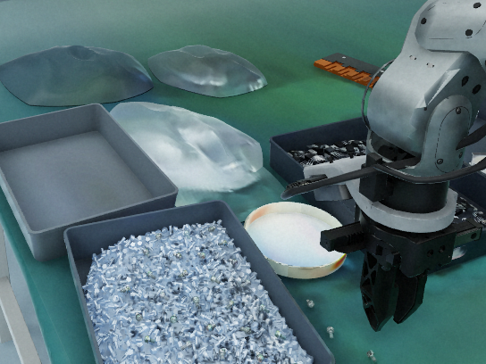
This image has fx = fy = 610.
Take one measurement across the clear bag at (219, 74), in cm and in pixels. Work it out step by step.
Real size ≈ 19.1 cm
Endpoints: (151, 57), (265, 86)
Size in pixels = √((265 − 151)² + (86 − 57)²) = 118 px
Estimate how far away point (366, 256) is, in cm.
43.5
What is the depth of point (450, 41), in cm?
36.3
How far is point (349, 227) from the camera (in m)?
0.437
